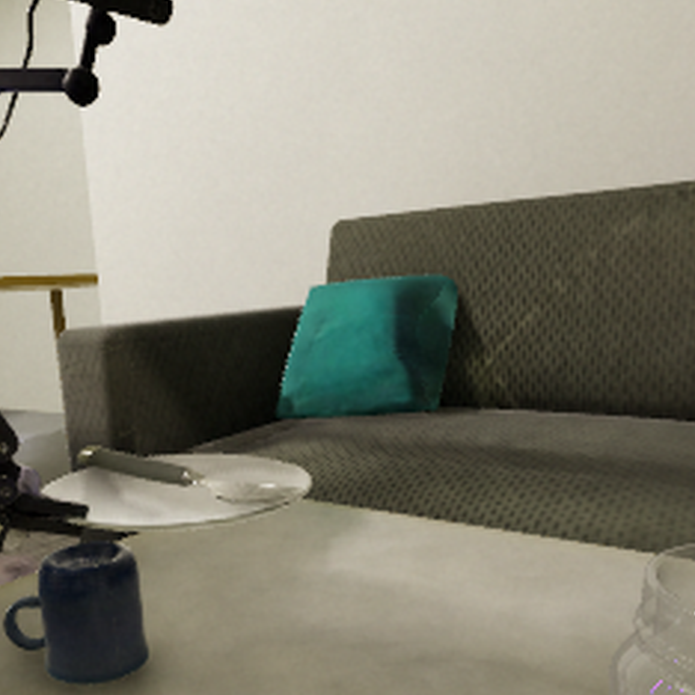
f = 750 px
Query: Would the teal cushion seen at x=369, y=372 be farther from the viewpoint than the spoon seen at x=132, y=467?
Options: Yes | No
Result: Yes
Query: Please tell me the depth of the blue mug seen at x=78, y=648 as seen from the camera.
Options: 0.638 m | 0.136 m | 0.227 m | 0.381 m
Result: 0.381 m
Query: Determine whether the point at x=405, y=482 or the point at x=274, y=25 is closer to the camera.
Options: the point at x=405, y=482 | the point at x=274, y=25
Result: the point at x=405, y=482
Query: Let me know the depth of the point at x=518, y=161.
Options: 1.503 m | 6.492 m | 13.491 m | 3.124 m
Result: 1.503 m
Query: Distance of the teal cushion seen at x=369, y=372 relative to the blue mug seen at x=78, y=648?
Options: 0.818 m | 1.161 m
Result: 0.818 m
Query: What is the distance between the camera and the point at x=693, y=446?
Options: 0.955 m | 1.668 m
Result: 0.955 m
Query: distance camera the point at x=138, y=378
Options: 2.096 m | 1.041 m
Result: 1.041 m
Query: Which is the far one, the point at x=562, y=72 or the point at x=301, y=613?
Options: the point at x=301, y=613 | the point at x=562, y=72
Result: the point at x=562, y=72
